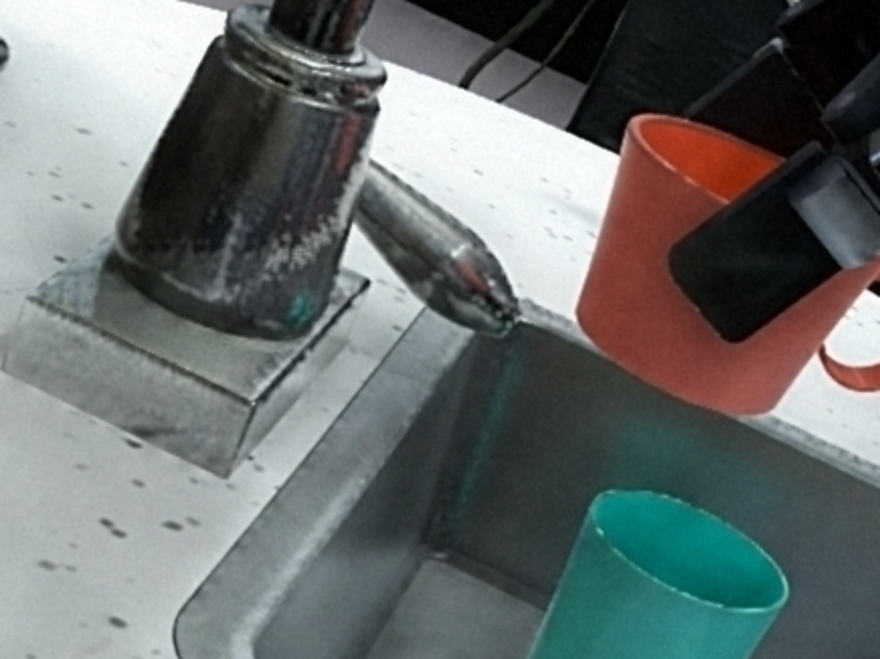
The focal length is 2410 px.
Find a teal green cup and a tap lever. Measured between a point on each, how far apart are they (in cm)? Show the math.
Teal green cup: at (692, 613), depth ≈ 51.6 cm
Tap lever: at (417, 225), depth ≈ 53.8 cm
Offset across the image ≈ 10.4 cm
Depth offset = 53.8 − 51.6 = 2.2 cm
Total distance = √(offset across the image² + depth offset²) = √(10.4² + 2.2²) = 10.6 cm
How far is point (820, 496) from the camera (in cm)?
61.3
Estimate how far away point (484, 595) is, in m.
0.627
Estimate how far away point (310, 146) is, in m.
0.478
